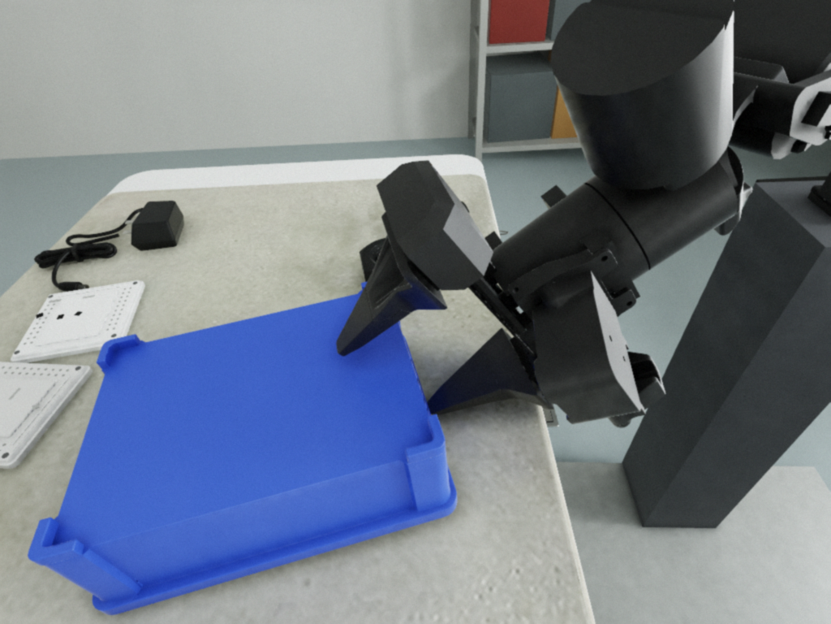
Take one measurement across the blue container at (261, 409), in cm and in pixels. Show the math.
Actual size: about 18.2 cm
Edges: (66, 491), (421, 385)
Apparent size = sqrt((421 - 66)^2 + (491 - 385)^2) = 370 px
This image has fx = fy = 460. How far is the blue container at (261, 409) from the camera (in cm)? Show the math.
Depth = focal length * actual size / apparent size = 460 * 18.2 / 370 = 22.6 cm
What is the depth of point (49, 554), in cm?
19.6
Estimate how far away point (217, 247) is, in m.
0.487
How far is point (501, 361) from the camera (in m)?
0.303
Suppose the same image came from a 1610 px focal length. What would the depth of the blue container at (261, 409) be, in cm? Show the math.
Depth = focal length * actual size / apparent size = 1610 * 18.2 / 370 = 79.2 cm
